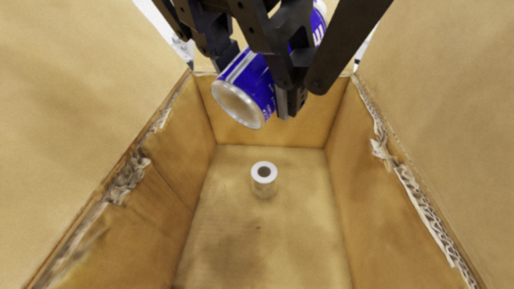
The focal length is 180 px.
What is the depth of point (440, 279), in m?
0.11
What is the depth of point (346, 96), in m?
0.26
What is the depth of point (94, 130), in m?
0.14
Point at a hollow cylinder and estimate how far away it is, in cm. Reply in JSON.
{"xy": [266, 178], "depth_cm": 25.8}
